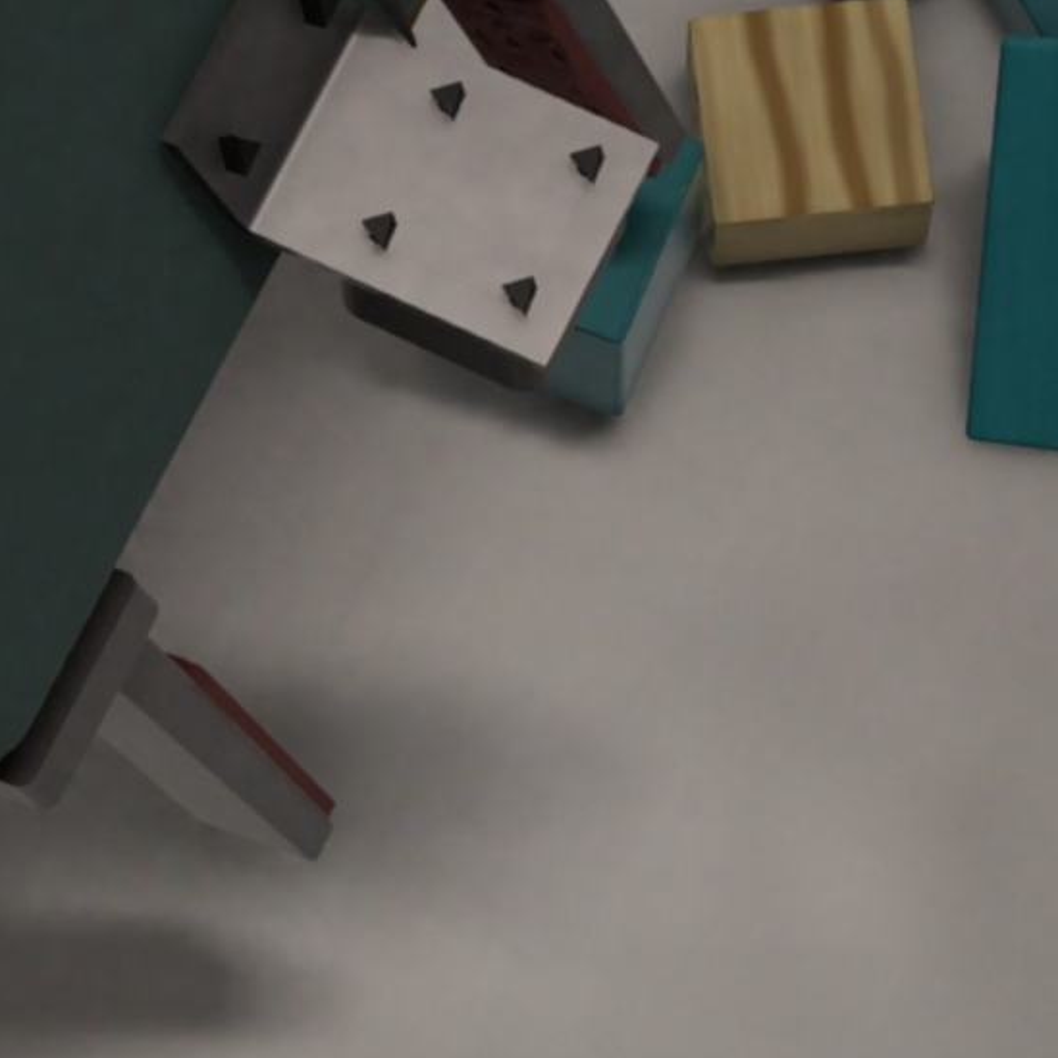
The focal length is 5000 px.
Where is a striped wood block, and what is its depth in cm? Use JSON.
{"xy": [823, 103], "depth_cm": 65.5}
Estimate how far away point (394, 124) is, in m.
0.517
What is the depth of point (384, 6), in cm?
51.5
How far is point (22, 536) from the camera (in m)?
0.501
